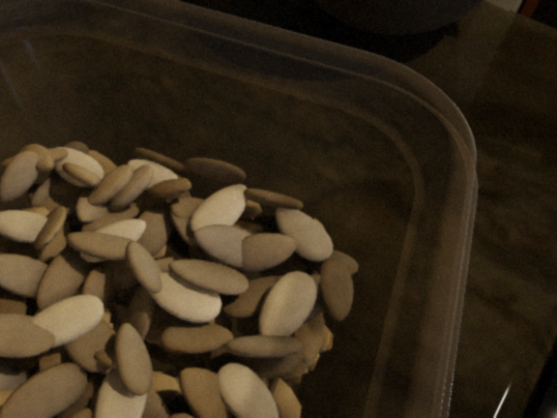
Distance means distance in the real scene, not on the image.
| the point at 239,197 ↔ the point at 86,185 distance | 44mm |
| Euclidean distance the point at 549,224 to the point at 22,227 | 176mm |
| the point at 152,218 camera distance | 135mm |
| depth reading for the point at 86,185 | 137mm |
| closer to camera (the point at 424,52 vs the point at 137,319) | The point at 137,319 |
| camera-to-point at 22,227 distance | 125mm |
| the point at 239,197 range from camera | 135mm |
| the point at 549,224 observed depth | 181mm |
